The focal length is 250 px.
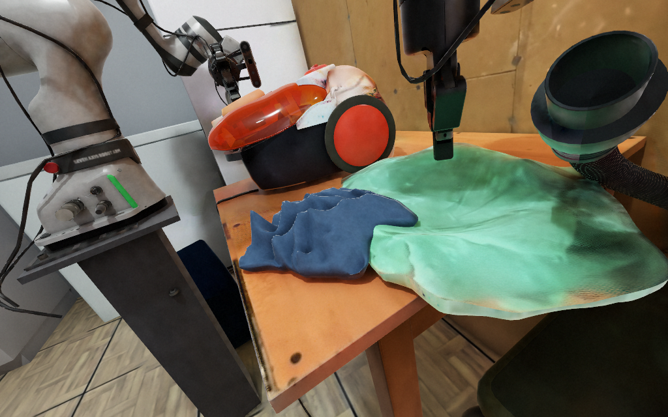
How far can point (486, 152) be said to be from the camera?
345 millimetres

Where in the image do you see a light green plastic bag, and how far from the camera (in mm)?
(548, 232), 200 mm

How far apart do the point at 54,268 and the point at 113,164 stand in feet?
0.666

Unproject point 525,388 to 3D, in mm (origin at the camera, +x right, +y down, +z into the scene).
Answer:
(223, 210, 287)

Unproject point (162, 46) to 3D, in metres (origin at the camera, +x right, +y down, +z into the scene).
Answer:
(-0.489, -0.462, 0.702)

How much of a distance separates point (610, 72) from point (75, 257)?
0.692m

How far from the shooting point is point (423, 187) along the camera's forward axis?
1.087 feet

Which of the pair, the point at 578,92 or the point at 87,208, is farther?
the point at 87,208

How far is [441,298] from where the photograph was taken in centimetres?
16.2

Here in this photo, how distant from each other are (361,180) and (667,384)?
412mm

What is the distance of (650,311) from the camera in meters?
0.331

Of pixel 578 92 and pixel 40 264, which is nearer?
pixel 578 92

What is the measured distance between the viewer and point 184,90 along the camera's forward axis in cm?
160.8

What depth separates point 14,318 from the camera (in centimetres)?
119.6

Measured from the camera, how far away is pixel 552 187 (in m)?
0.258

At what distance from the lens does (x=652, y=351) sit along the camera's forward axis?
0.291 meters

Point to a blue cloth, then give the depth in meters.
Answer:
(303, 240), 0.247 meters

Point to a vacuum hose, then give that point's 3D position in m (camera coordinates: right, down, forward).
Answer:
(596, 101), at (0.157, -0.064, 0.148)

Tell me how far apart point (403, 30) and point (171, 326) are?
738 mm

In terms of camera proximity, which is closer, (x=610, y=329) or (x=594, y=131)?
(x=594, y=131)
